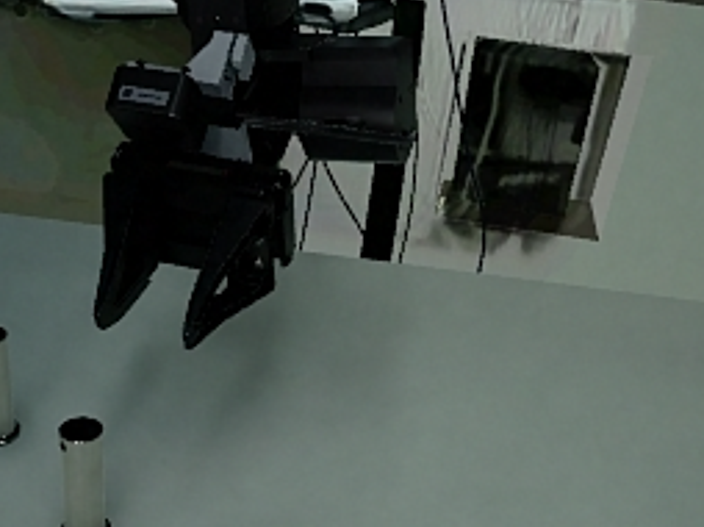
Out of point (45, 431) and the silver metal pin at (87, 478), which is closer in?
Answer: The silver metal pin at (87, 478).
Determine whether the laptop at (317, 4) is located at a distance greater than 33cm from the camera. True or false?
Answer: True.
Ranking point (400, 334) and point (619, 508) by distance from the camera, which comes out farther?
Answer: Point (400, 334).
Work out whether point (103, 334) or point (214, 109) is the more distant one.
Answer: Point (103, 334).
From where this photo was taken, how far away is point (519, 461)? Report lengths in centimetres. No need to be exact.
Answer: Approximately 55cm.
